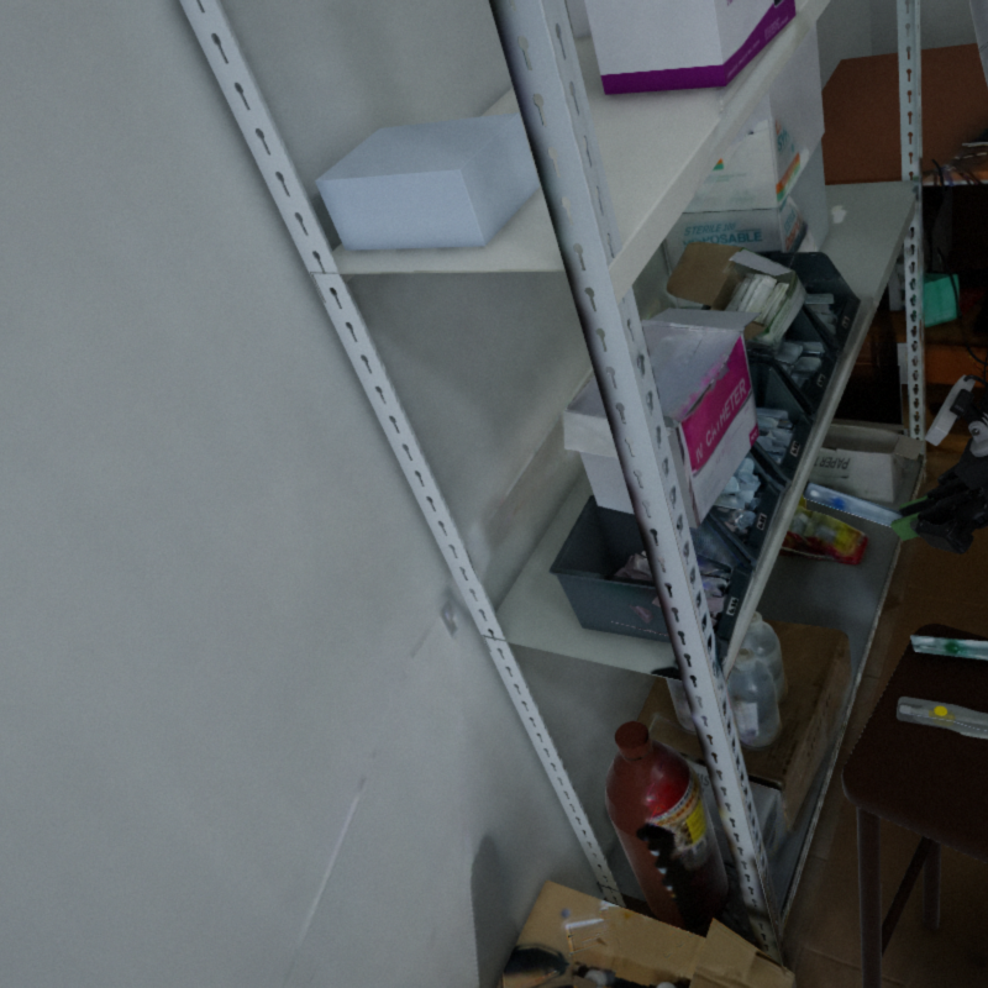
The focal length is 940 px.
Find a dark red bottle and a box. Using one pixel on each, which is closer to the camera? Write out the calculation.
Dark red bottle: at (679, 854), depth ~ 136.4 cm
Box: at (436, 205), depth ~ 79.9 cm
Compare the depths: 79.9 < 136.4
Closer to the camera: box
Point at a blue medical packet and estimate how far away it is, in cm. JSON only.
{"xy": [884, 519], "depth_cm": 101.7}
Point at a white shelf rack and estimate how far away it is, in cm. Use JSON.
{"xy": [587, 168], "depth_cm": 67.3}
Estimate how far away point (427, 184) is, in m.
0.787
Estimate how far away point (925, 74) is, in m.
2.162
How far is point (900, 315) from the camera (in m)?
2.088
